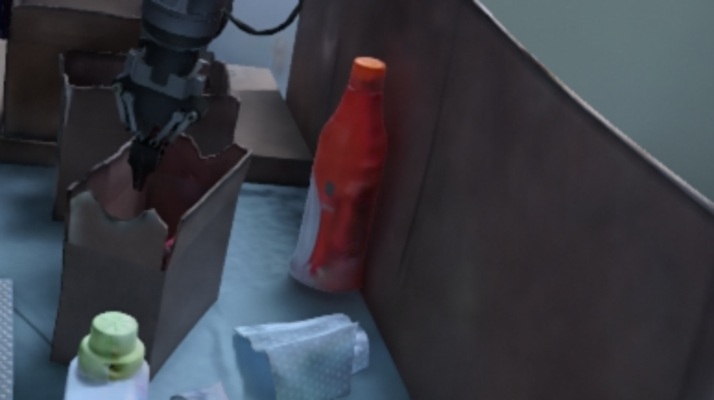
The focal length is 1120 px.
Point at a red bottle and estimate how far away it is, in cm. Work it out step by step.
Pixel: (334, 251)
Edges: (321, 289), (359, 92)
Span in the image = √((359 − 321)² + (289 − 92)²) = 201 px
Physical span ≈ 25.2 cm
Distance = focal length × physical span / span in the image = 1120 × 25.2 / 201 = 140.4 cm
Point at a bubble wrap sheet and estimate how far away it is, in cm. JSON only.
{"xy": [316, 351], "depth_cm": 116.8}
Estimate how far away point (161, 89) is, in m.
1.07
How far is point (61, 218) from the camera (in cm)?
143.1
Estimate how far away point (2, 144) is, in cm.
156.5
